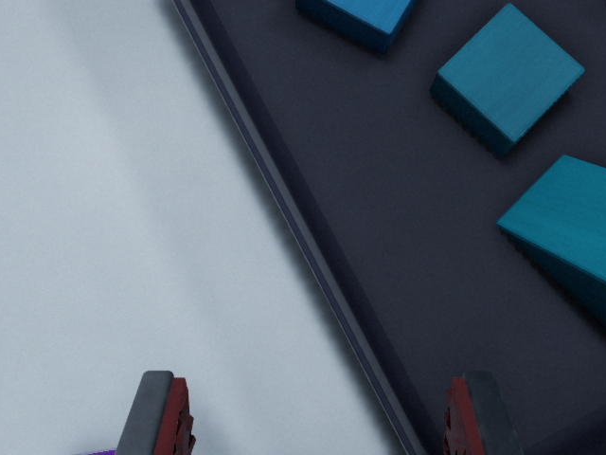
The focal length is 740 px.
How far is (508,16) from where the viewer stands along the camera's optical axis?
0.197 metres

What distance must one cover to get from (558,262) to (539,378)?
0.104 ft

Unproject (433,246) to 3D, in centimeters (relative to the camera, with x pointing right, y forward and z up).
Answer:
(3.5, 19.8, -0.5)

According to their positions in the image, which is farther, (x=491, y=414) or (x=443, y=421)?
(x=443, y=421)

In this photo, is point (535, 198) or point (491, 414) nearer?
point (491, 414)

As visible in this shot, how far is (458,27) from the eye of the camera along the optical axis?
211 millimetres

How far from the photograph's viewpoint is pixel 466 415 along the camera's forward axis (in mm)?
121

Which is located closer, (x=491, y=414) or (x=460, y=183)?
(x=491, y=414)

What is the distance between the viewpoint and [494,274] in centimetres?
19.7

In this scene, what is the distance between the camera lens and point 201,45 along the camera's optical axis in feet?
0.556

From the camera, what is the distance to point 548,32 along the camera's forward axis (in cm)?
21.1

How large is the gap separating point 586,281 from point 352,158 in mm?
68

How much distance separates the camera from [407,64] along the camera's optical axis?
209 millimetres

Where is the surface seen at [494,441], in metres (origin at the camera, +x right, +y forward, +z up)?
(0.030, 0.116, -0.034)

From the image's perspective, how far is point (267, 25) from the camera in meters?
0.211

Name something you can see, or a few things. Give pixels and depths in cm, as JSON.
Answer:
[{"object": "teal square block", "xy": [493, 64], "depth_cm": 19.4}]

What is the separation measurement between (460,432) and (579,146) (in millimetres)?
113
